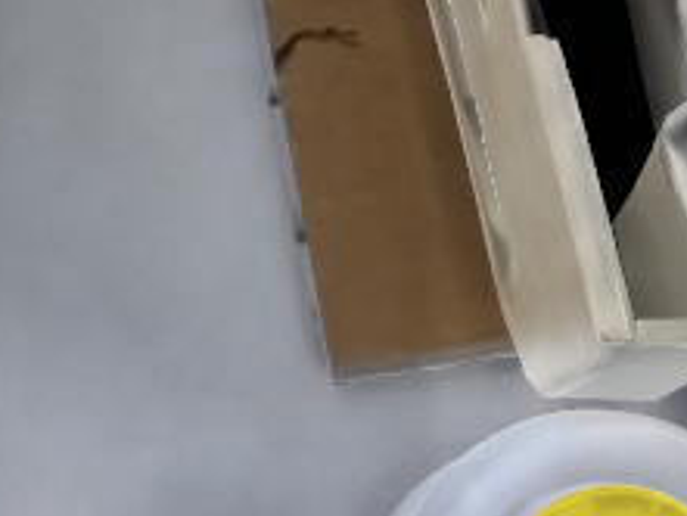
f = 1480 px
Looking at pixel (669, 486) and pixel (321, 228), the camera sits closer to pixel (669, 486).
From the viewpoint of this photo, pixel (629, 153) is 257 mm away.
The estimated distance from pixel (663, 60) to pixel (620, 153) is 21 mm.
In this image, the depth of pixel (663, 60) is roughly 242 mm.
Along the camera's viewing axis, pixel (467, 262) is 273 mm out.
